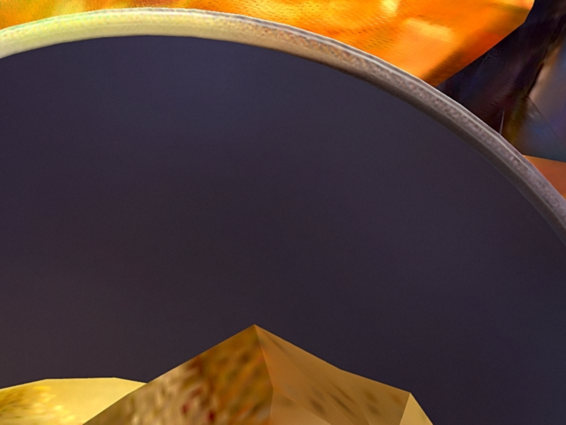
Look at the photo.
**Depth of the point at 331,72 from the viewer?**
190 mm.

**distance from camera to the point at 552,89?**
541 mm.

**How far is the point at 355,94 from me, looking through this camera?**
195 mm.

**The point at 329,154: less than 500 mm from camera? Return a boolean.**
True

